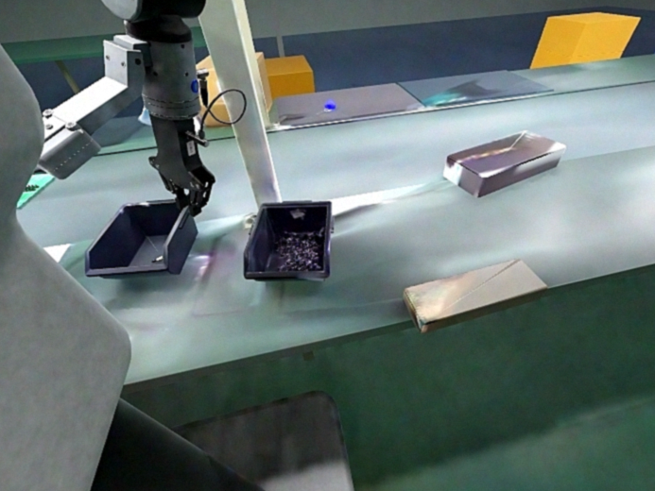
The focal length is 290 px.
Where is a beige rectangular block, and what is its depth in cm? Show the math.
Pixel: (462, 302)
Edge pixels: (409, 312), (537, 275)
Size in the image = √((537 - 409)² + (312 - 275)²) = 133 px
Physical size ≈ 20.3 cm
Depth = focal length × physical size / size in the image = 290 × 20.3 / 133 = 44.3 cm
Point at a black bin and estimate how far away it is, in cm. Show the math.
Pixel: (262, 265)
Edge pixels: (247, 240), (329, 240)
Size in the image = 329 - 247 = 82 px
Physical size ≈ 12.7 cm
Depth = focal length × physical size / size in the image = 290 × 12.7 / 82 = 44.9 cm
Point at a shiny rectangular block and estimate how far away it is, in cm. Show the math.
Pixel: (508, 160)
Edge pixels: (450, 180), (562, 143)
Size in the image = √((562 - 450)² + (180 - 143)²) = 118 px
Physical size ≈ 27.4 cm
Depth = focal length × physical size / size in the image = 290 × 27.4 / 118 = 67.3 cm
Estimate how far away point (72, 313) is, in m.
0.169
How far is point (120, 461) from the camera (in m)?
0.219
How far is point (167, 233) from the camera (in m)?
0.575
